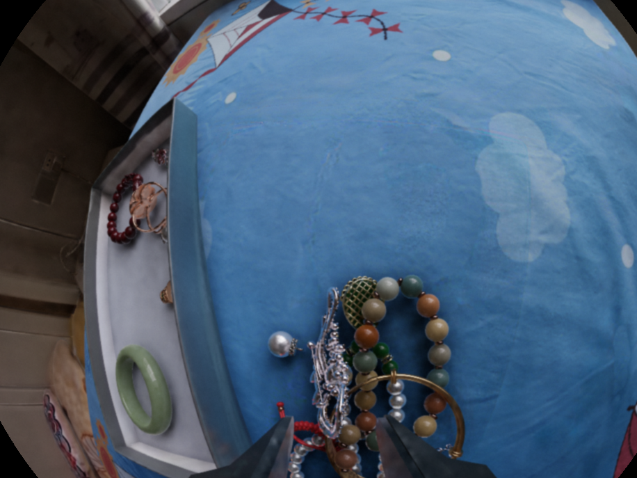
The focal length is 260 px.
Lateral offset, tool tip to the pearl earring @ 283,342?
left: 2.4 cm
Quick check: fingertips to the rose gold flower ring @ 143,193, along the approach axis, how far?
10.3 cm
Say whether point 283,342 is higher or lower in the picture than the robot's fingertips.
higher
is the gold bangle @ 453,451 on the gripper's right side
yes
